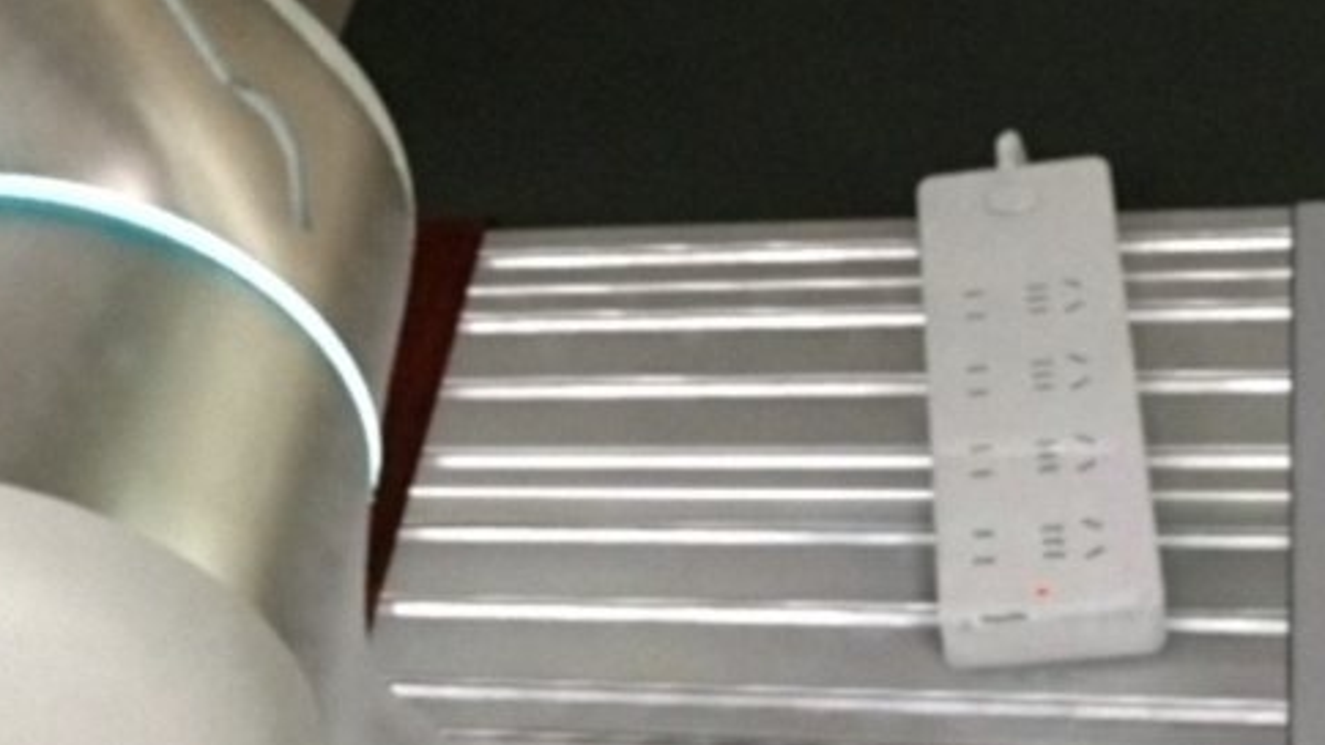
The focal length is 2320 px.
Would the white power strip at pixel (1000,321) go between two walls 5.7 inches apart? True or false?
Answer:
True.
